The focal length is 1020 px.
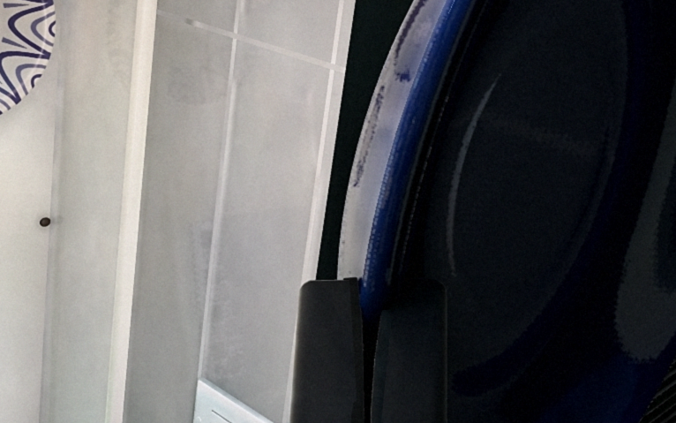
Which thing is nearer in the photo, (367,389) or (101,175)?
(367,389)

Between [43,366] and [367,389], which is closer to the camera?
[367,389]

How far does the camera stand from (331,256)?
0.862 ft

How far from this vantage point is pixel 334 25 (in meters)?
0.700

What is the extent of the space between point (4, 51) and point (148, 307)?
0.249m

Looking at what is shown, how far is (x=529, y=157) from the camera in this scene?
17.7cm

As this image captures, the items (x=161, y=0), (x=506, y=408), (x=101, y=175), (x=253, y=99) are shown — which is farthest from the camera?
(x=101, y=175)

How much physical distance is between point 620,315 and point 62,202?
779 millimetres

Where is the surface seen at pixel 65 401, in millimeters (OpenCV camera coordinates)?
(-261, 182, 976)

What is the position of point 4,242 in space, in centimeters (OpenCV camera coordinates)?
(-30.1, 2.8, 92.2)

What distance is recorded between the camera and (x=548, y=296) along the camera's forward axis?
19.8cm

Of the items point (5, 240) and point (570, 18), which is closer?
point (570, 18)

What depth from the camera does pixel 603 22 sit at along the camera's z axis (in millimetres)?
181

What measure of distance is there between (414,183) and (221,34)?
68.5cm

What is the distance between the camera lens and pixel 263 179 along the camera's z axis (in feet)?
2.528

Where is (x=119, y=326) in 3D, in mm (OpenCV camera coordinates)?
(-195, 102, 909)

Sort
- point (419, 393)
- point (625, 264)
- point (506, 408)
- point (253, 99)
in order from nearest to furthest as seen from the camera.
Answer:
point (419, 393) < point (506, 408) < point (625, 264) < point (253, 99)

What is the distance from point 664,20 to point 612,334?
0.066 m

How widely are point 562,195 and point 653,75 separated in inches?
1.42

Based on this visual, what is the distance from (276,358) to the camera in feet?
2.589

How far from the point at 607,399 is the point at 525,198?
0.183 feet

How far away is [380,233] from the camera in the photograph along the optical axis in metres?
0.116

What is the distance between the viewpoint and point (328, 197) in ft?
0.855
